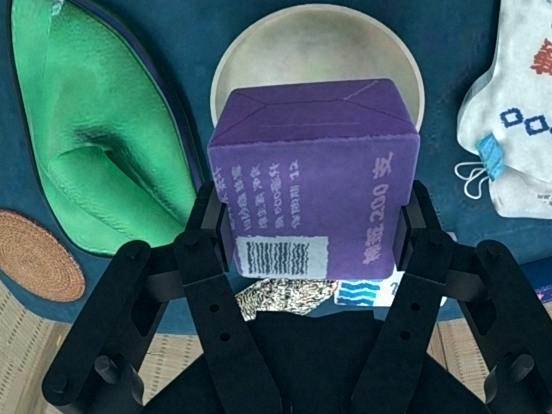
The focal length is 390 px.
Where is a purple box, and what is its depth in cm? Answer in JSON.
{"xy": [360, 149], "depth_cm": 11.9}
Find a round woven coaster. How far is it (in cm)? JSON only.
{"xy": [38, 263], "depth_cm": 37.6}
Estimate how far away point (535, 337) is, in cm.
8.3
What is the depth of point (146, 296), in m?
0.113
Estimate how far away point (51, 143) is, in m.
0.244
